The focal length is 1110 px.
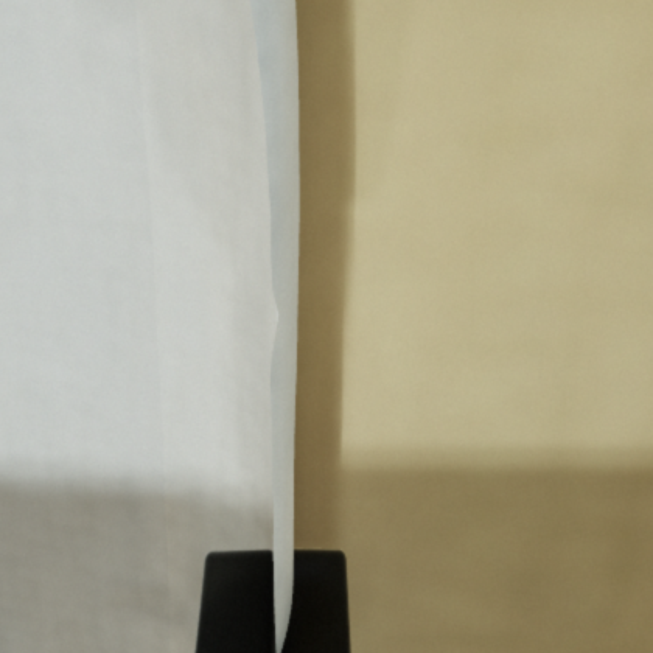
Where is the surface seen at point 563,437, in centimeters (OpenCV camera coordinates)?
(3.3, 1.5, 15.6)

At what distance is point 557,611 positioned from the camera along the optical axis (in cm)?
17.2

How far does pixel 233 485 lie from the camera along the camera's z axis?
0.428ft

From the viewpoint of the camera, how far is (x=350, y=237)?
5.47 inches

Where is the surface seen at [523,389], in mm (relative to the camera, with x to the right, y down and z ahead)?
(27, 8, 152)

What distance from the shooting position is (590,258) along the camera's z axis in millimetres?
142

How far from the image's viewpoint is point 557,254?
142 mm

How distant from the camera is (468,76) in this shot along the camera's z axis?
0.425ft

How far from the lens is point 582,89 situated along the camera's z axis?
0.430 feet

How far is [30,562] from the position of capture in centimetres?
15.4

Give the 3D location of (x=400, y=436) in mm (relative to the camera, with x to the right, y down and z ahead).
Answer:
(10, 15, 154)

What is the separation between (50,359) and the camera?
135 millimetres
